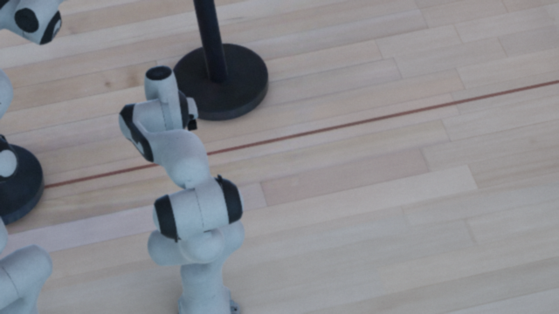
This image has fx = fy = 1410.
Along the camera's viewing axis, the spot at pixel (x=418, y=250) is 407 centimetres out.
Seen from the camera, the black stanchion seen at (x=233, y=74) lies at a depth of 453 centimetres.
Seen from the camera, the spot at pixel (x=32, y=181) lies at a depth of 426 centimetres.
